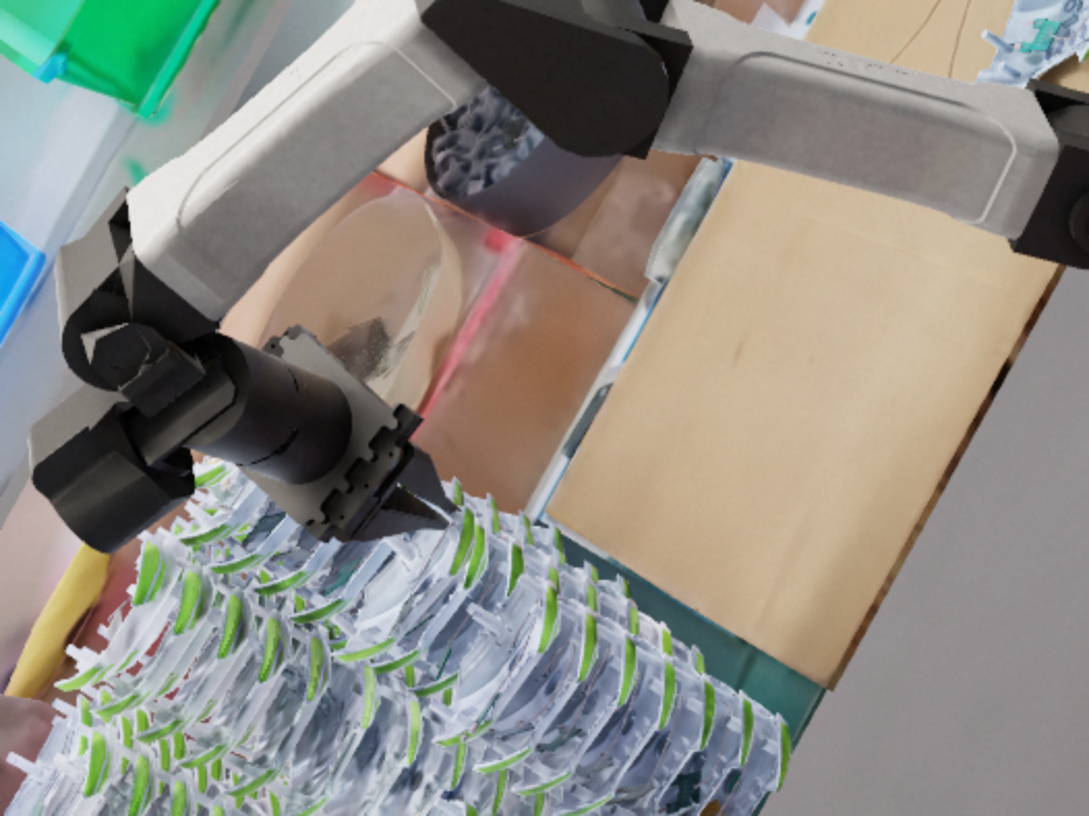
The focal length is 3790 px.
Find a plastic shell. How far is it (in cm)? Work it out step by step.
Pixel: (489, 682)
Endpoints: (443, 716), (542, 579)
Apparent size = sqrt((542 - 443)^2 + (716 - 579)^2) = 169 px
Actual size: about 9.1 cm
Depth = focal length * actual size / apparent size = 3790 * 9.1 / 169 = 204.1 cm
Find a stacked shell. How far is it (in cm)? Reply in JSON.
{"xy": [239, 622], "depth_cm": 206.1}
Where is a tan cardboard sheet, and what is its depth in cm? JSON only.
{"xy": [845, 342], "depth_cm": 217.4}
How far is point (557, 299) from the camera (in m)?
2.393
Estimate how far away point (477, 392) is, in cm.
238.3
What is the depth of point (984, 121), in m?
1.803
